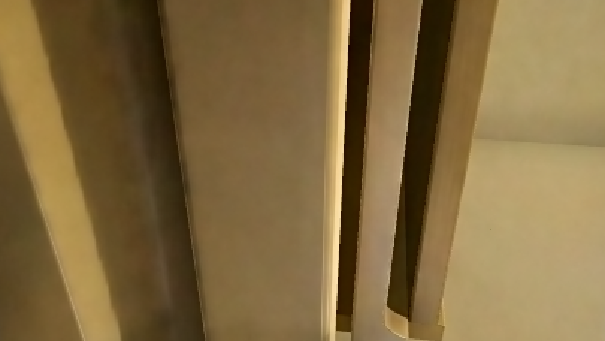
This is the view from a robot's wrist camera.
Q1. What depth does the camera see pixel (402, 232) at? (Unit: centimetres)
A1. 50 cm

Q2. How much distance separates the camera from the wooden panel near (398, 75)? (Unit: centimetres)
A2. 29 cm

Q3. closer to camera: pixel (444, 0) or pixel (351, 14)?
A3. pixel (444, 0)

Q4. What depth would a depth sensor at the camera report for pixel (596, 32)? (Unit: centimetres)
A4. 85 cm

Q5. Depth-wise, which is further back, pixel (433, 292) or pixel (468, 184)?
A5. pixel (468, 184)

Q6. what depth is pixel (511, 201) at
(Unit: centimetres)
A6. 79 cm

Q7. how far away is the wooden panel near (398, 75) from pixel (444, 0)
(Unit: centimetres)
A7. 8 cm

